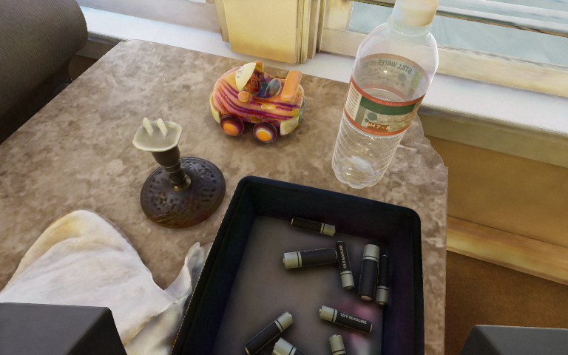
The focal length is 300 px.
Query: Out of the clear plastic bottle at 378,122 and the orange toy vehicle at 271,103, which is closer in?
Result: The clear plastic bottle
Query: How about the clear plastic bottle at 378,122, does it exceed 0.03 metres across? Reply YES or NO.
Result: YES
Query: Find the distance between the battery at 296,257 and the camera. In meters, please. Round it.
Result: 0.28 metres
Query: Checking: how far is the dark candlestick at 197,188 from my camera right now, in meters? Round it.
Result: 0.33 metres
